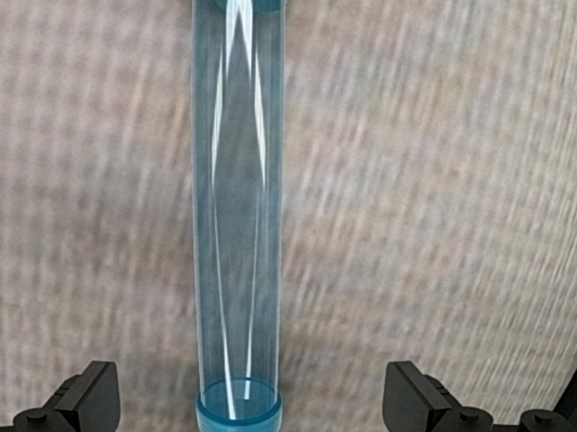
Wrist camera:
Looking at the surface at x=288, y=368 and the surface at x=7, y=329, the camera sits closer to the surface at x=7, y=329.
Looking at the surface at x=163, y=392 and the surface at x=548, y=374, the camera sits closer to the surface at x=163, y=392.
From the viewpoint of this photo, the surface at x=417, y=167 is 17.6 cm away.
The range from the camera to the surface at x=326, y=335 is 18.5 cm.
